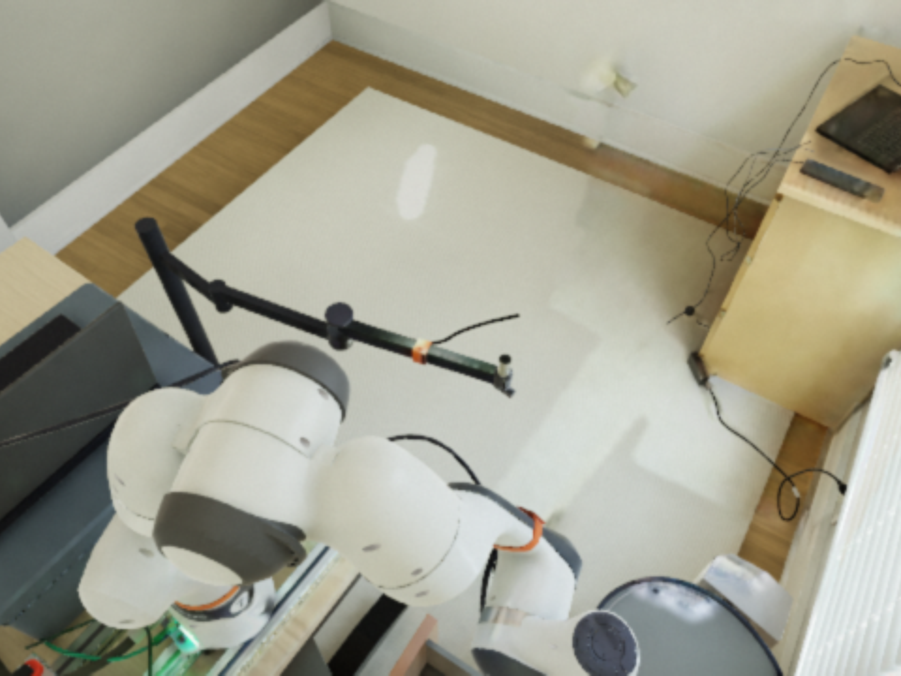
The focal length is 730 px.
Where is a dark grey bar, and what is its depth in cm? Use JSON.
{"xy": [838, 179], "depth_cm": 175.3}
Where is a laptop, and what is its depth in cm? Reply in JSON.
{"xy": [879, 130], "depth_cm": 187.4}
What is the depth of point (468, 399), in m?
2.270
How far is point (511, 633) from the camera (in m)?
0.791
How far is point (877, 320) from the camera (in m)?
1.881
